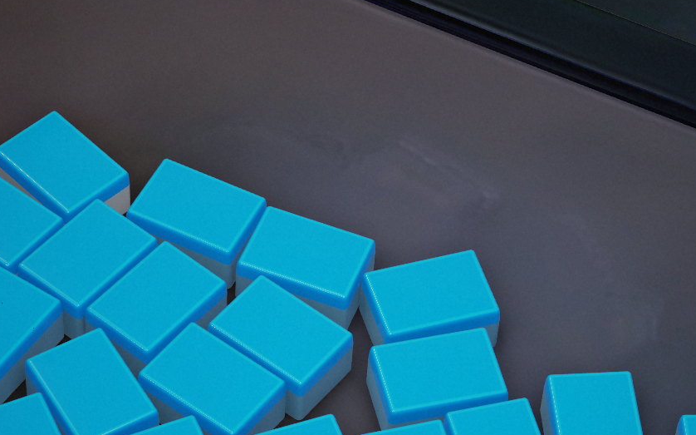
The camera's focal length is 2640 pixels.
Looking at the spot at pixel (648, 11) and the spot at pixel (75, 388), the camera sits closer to the spot at pixel (75, 388).
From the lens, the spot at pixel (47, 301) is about 1103 mm away.
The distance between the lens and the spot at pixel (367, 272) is 1121 mm.
